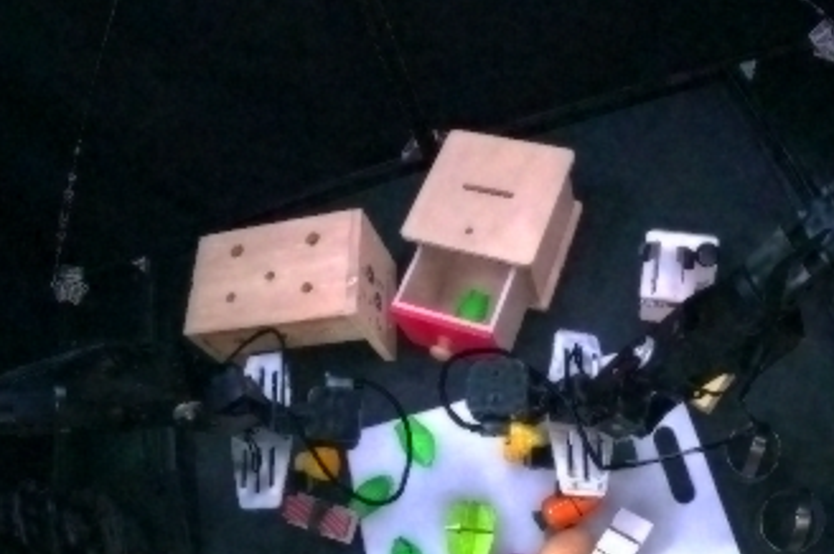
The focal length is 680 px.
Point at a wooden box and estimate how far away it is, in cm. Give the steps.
Position in the image: (507, 204)
Opposite edges: (404, 221), (559, 273)
Size in the image = sqrt((559 - 404)^2 + (273 - 221)^2) = 163 px
Physical size: about 18.8 cm
Distance = focal length * physical size / size in the image = 680 * 18.8 / 163 = 78.4 cm
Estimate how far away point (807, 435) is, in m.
0.647
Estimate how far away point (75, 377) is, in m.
0.422
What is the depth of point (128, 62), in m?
0.651
